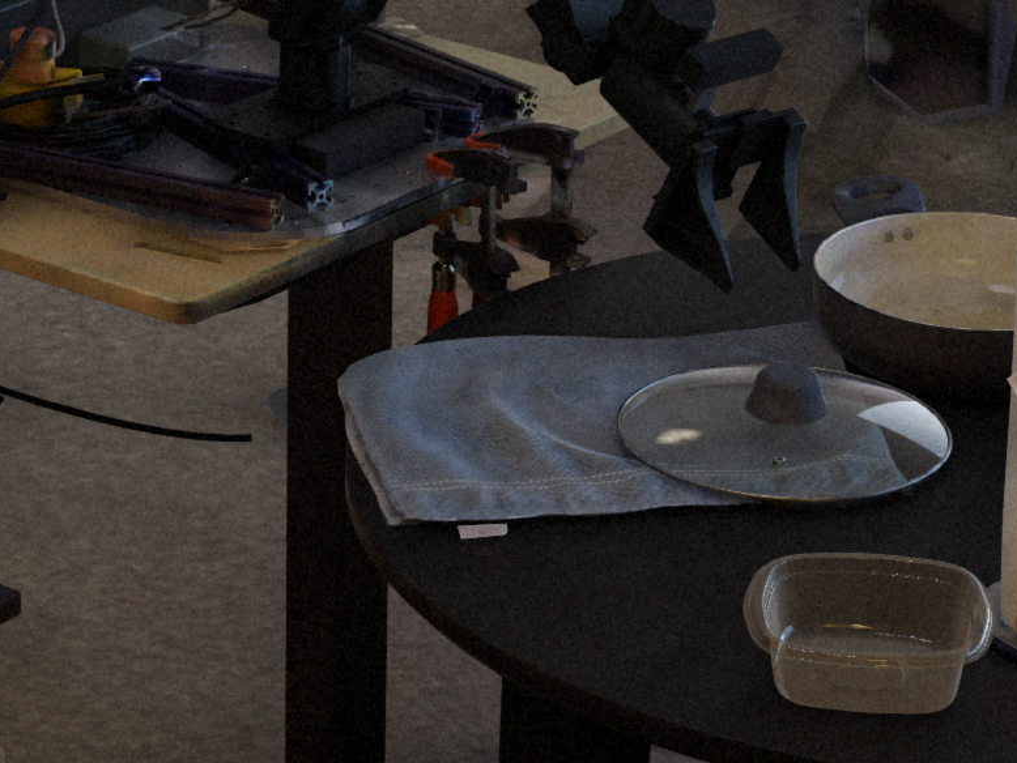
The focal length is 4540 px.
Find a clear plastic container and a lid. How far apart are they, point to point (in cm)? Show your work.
Clear plastic container: pixel (876, 640), depth ~ 330.7 cm
Lid: pixel (750, 448), depth ~ 354.9 cm
Gap across the image ~ 15.9 cm
Depth gap = 354.9 - 330.7 = 24.2 cm
Distance = sqrt(gap across the image**2 + depth gap**2) = sqrt(15.9**2 + 24.2**2) = 29.0 cm
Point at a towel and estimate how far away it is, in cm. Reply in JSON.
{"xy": [547, 439], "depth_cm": 359.3}
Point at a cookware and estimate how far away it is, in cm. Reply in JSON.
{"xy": [880, 273], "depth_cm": 390.6}
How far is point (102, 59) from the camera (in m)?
4.16
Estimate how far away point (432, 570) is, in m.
3.39
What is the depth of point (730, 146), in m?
3.62
